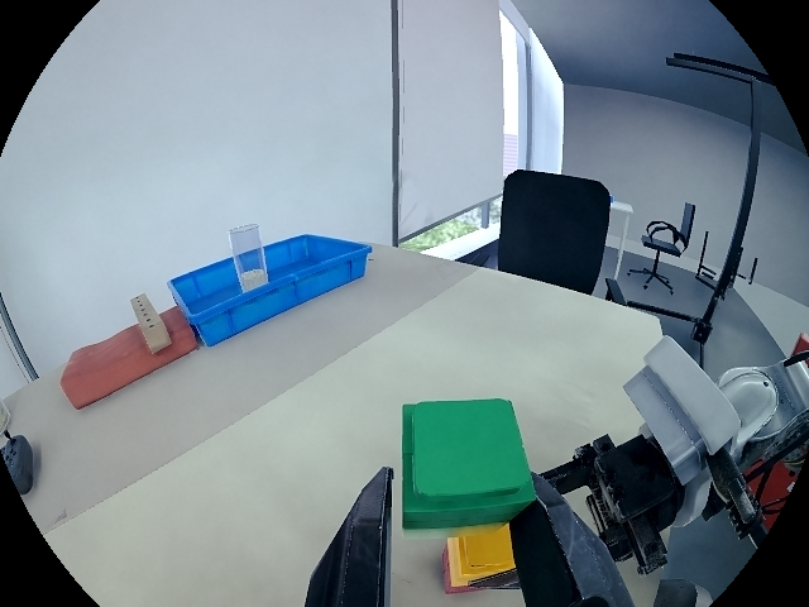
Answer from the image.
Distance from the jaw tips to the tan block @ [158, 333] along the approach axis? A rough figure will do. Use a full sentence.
The remaining forward travel before the fingers are even with the tan block @ [158, 333] is 20 centimetres.
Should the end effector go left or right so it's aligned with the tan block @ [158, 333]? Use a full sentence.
Aligning the TCP with the tan block @ [158, 333] requires a shift to the left.
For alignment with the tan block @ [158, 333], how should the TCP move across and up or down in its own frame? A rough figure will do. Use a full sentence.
The sideways and vertical offset from the gripper's axis to the tan block @ [158, 333] is 33 centimetres to the left and 5 centimetres down.
